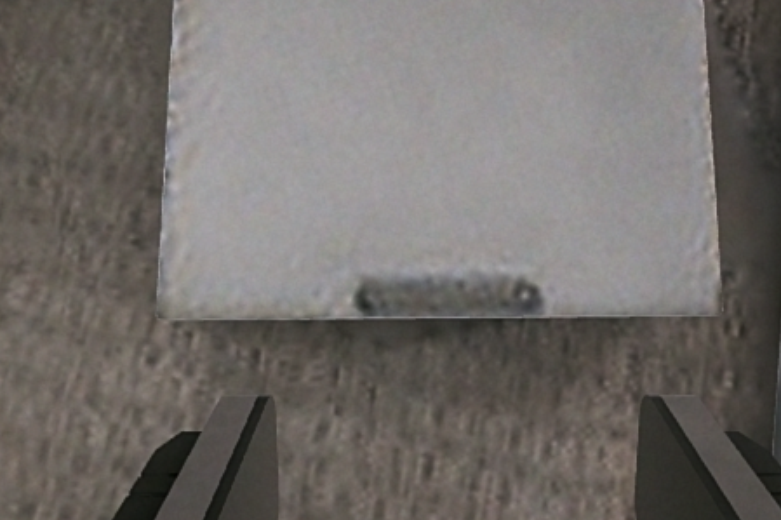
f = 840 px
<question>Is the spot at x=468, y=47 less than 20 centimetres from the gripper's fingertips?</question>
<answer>Yes.</answer>
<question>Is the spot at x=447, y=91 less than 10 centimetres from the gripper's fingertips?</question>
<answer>Yes.</answer>
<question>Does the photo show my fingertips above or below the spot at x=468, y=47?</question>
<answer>Below.</answer>
